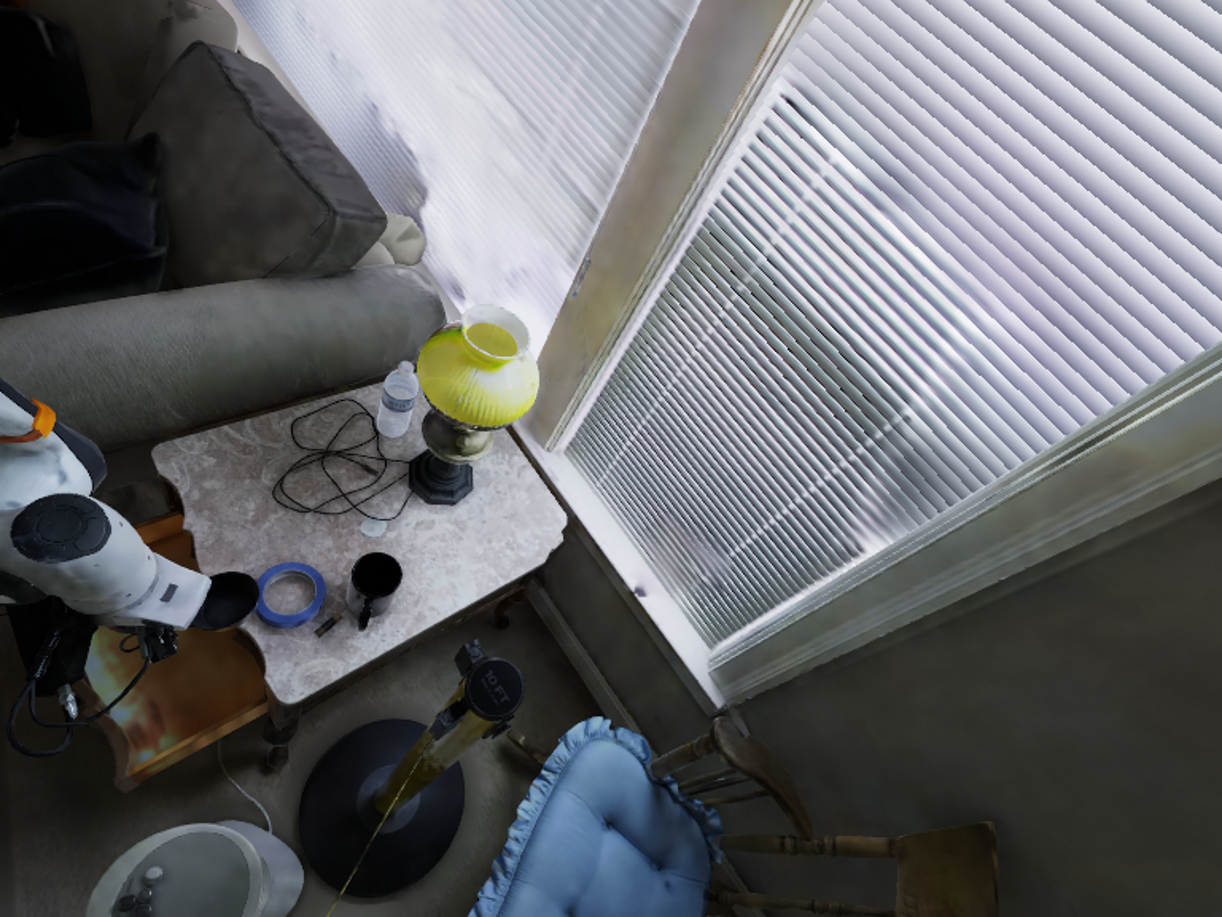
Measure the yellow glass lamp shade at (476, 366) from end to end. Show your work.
Real size ≈ 18.1 cm
Opposite edges: (463, 313), (492, 426)
Size in pixels = √((492 - 463)² + (426 - 313)²) = 117 px
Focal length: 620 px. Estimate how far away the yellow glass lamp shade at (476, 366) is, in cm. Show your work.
Depth = focal length × real size / size in pixels = 620 × 18.1 / 117 = 95.9 cm
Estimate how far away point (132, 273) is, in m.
1.22
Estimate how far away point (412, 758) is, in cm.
93.2
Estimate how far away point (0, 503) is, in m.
0.60
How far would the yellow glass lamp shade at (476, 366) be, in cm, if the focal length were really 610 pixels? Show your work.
Depth = focal length × real size / size in pixels = 610 × 18.1 / 117 = 94.4 cm
